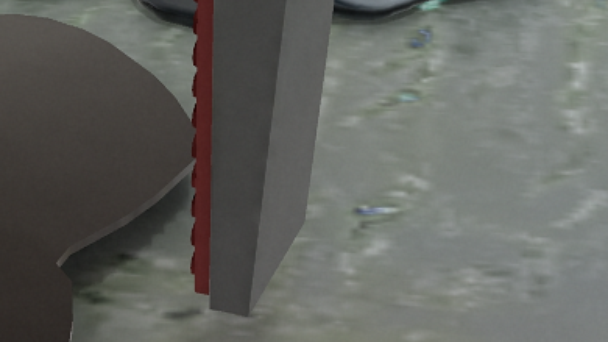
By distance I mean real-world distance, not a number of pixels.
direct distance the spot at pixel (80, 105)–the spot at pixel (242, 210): 6.6 cm
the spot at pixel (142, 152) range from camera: 30.7 cm
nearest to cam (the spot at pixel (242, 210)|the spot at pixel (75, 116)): the spot at pixel (242, 210)
